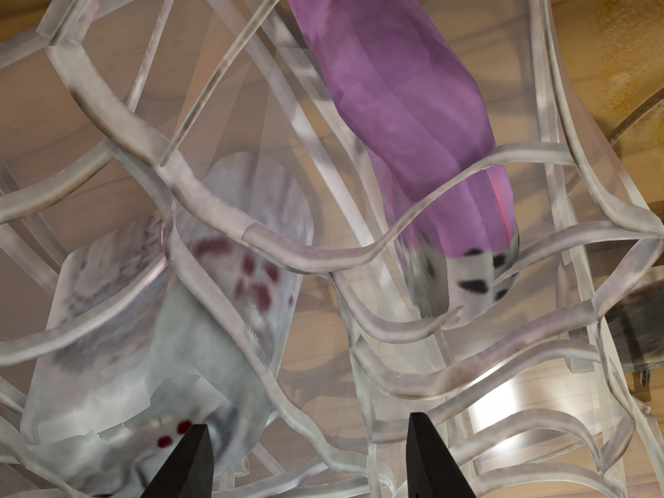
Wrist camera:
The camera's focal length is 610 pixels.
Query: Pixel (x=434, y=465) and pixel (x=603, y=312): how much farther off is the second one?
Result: 44 mm.
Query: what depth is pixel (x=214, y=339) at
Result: 170 mm.
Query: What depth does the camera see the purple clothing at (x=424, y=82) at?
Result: 121 mm.
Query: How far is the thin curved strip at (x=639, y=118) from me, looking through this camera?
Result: 209 mm.
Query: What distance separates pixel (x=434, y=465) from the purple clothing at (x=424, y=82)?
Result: 72 mm.
